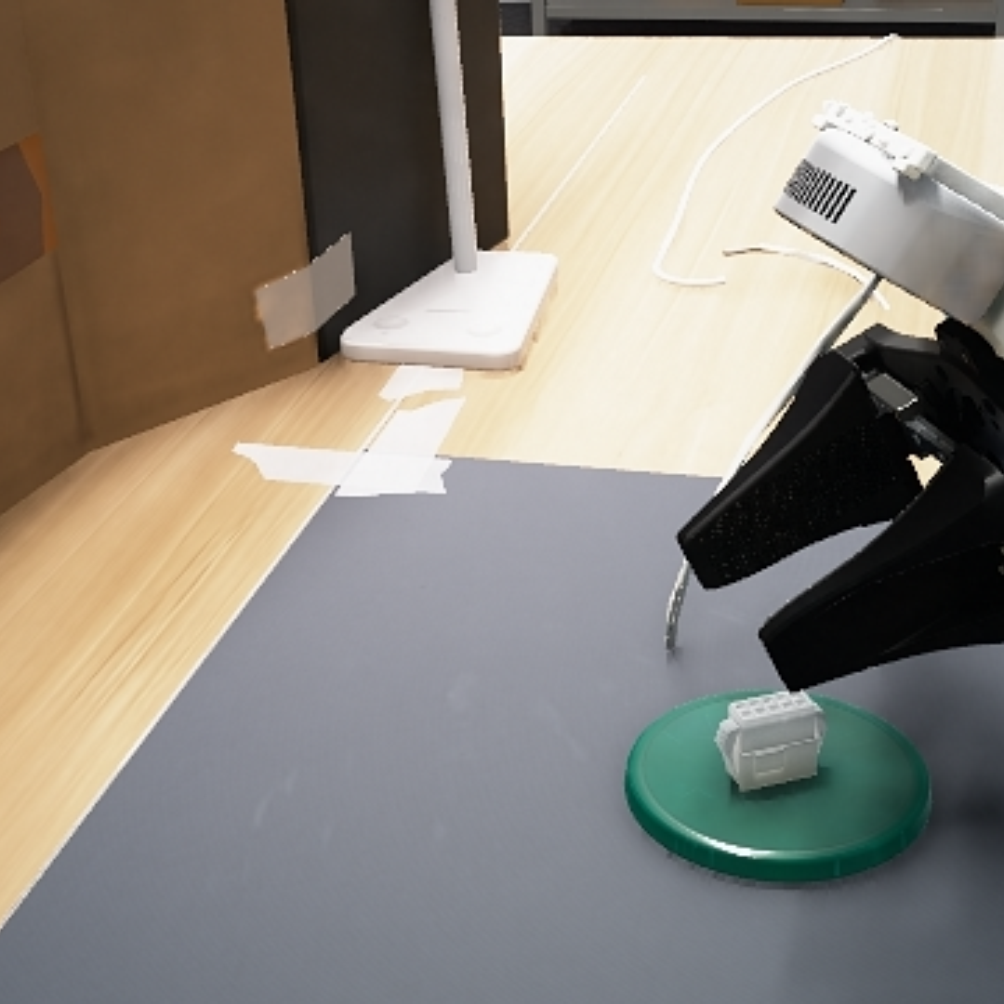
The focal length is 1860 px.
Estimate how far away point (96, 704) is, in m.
0.623
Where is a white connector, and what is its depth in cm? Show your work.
Position in the image: (779, 720)
Edge pixels: (722, 750), (828, 726)
Apparent size = √((828 - 722)² + (750 - 726)²) = 109 px
True size ≈ 3.3 cm
Depth = focal length · true size / apparent size = 1860 · 3.3 / 109 = 56.3 cm
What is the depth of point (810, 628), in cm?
49.2
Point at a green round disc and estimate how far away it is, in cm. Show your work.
Position in the image: (815, 835)
Edge pixels: (624, 785), (930, 785)
Apparent size = 930 - 624 = 306 px
True size ≈ 8.7 cm
Depth = focal length · true size / apparent size = 1860 · 8.7 / 306 = 52.9 cm
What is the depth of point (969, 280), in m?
0.463
